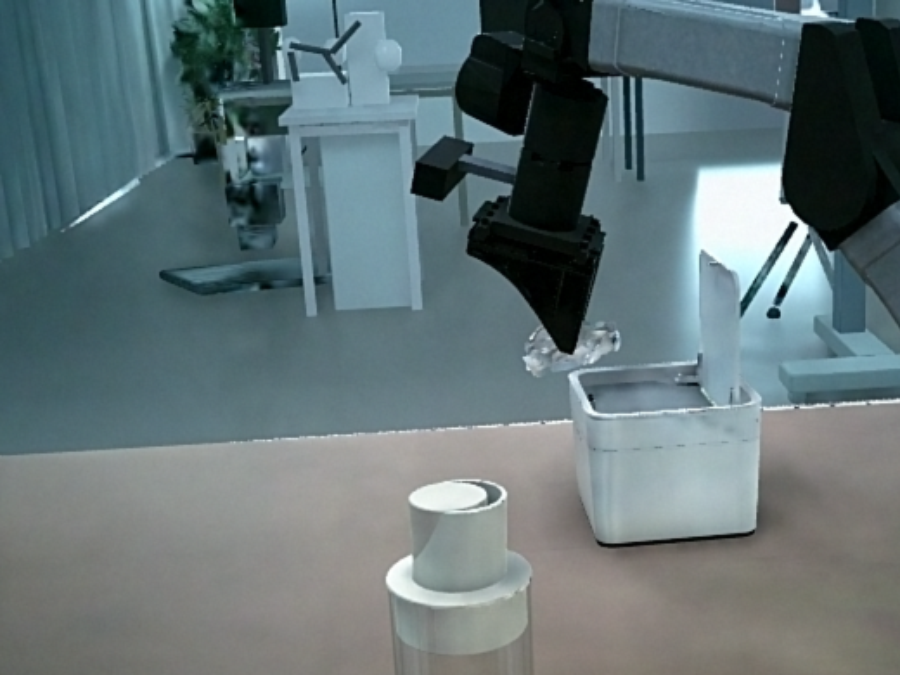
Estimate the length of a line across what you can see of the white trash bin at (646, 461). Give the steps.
True span ≈ 15.6 cm
Opposite edges: (571, 406), (754, 390)
Span in pixels = √((754 - 571)² + (406 - 390)²) = 184 px
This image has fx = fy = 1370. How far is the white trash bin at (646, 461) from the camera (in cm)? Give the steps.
Depth = focal length · true span / span in pixels = 1370 · 15.6 / 184 = 116.2 cm
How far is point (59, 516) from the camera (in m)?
1.274
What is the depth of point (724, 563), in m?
1.107
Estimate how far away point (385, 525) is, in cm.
121.8
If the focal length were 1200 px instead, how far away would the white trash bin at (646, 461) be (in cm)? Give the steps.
Depth = focal length · true span / span in pixels = 1200 · 15.6 / 184 = 101.7 cm
